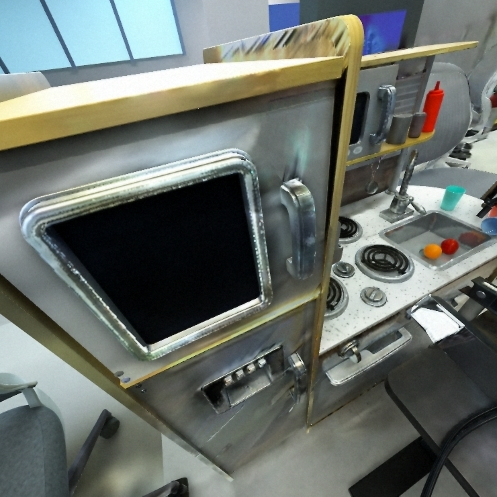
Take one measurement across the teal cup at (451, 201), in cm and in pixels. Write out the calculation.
Actual size: about 7.8 cm
Endpoints: (448, 210), (457, 186)
Apparent size = sqrt((457 - 448)^2 + (210 - 186)^2) = 26 px
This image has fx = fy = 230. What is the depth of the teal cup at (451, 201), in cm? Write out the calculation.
Depth = focal length * actual size / apparent size = 230 * 7.8 / 26 = 69.0 cm
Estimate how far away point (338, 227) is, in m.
0.274
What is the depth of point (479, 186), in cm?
98.2
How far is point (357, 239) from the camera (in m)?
0.660
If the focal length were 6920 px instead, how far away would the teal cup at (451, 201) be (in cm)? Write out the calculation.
Depth = focal length * actual size / apparent size = 6920 * 7.8 / 26 = 2076.0 cm
